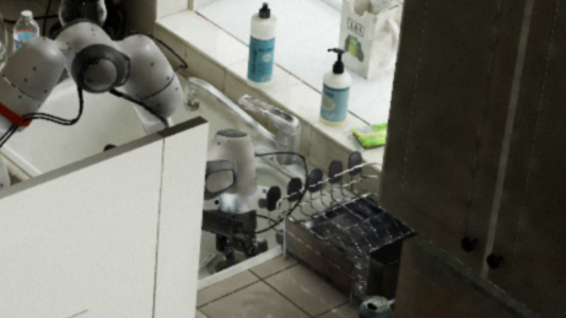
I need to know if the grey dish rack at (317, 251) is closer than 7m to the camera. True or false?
True

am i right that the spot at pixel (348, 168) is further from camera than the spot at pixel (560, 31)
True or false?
True

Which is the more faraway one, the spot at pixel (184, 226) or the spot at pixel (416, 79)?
spot at pixel (416, 79)

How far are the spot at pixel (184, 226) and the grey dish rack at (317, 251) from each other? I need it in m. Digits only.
1.67

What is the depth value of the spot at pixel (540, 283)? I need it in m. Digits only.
3.44

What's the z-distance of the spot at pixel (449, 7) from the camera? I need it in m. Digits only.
3.41

